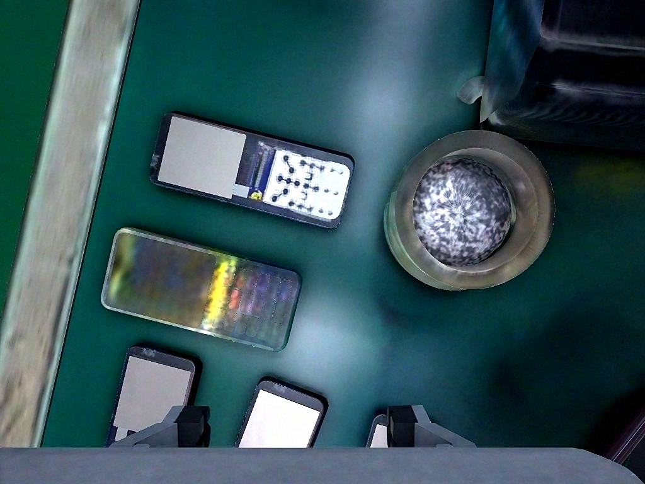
Question: Does the gap between the lens and the thick round ring near [522, 251] exceed 400 mm? Answer yes or no.
Answer: no

Question: what is the distance from camera to the phone assembly near [249, 178] minus the distance to pixel [430, 150]
Answer: approx. 39 mm

Question: Are the camera and pixel [568, 143] separated by more than 560 mm? Answer yes or no.
Answer: no

Question: distance from camera to pixel [388, 17]?
Answer: approx. 301 mm

Question: Is the camera more than 63 mm away from pixel [87, 479]? Answer yes or no.
Answer: yes

Question: Camera distance of pixel [215, 307]?
Answer: approx. 301 mm

